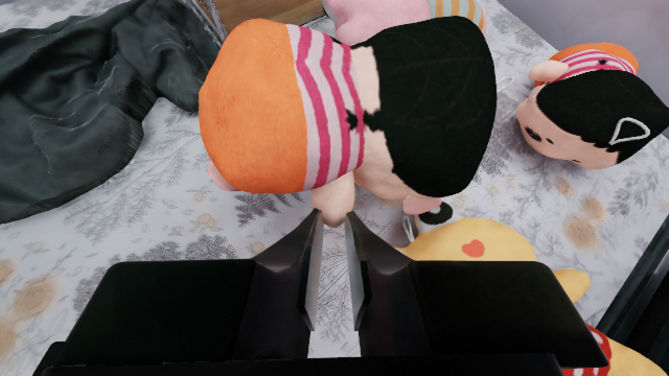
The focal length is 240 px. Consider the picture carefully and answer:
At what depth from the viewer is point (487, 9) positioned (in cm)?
38.8

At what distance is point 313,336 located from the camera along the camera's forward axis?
0.213 meters

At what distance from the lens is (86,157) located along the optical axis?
215 mm

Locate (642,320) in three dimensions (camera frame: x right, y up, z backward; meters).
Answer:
(0.328, -0.141, -0.255)

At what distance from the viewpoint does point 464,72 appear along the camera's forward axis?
0.119 metres

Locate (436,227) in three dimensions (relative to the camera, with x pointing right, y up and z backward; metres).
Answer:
(0.085, -0.033, -0.200)

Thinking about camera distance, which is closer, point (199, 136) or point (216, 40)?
point (199, 136)

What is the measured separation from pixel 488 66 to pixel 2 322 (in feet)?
1.294

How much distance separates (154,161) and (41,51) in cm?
14.0

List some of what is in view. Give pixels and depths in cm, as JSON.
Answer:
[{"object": "stuffed doll", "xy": [411, 111], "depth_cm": 12.1}, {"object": "stuffed toy", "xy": [574, 88], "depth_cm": 23.4}]

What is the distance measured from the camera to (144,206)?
23.4 centimetres

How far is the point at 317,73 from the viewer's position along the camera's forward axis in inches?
4.05

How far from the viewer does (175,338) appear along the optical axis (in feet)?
0.094

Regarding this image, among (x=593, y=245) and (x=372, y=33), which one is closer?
(x=372, y=33)

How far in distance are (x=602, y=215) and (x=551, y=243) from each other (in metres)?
0.085

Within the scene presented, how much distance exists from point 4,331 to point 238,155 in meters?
0.272

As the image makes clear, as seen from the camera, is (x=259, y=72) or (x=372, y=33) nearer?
(x=259, y=72)

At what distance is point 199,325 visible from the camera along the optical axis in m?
0.030
